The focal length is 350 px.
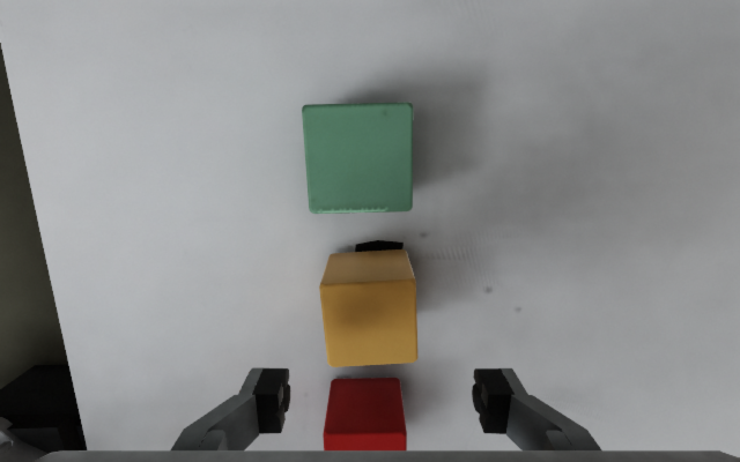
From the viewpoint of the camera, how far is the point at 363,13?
18.1 centimetres

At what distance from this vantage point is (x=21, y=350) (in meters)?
0.432

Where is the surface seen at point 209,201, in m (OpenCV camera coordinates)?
(-0.094, -0.017, 0.208)

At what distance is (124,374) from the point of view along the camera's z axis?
24.0 centimetres

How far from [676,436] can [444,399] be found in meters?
0.173

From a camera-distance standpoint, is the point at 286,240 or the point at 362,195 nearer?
the point at 362,195

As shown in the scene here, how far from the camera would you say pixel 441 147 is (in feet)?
0.656

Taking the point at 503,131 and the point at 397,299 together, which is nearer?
the point at 397,299

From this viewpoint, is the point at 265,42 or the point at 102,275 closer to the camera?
the point at 265,42

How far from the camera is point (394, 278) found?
0.172 meters

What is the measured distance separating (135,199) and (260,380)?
0.141 meters

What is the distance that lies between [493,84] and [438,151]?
45mm

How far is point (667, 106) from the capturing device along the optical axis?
7.65 inches

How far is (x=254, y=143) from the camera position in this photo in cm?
19.9

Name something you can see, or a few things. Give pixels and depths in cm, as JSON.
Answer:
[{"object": "green block", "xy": [378, 136], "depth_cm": 15.1}, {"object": "yellow block", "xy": [355, 328], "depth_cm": 17.7}]

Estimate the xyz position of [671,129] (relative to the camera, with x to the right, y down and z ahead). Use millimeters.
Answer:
(168, -56, 198)

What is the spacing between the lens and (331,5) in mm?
180

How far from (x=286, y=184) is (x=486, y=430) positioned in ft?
0.509
